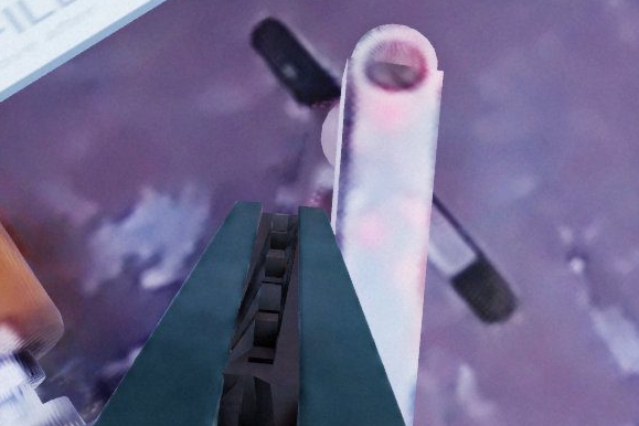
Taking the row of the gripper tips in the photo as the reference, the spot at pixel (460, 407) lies below it.
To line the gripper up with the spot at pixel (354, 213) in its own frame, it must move 1 centimeter up.
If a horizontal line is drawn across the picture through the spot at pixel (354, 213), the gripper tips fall below it.
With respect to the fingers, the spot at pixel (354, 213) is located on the right.
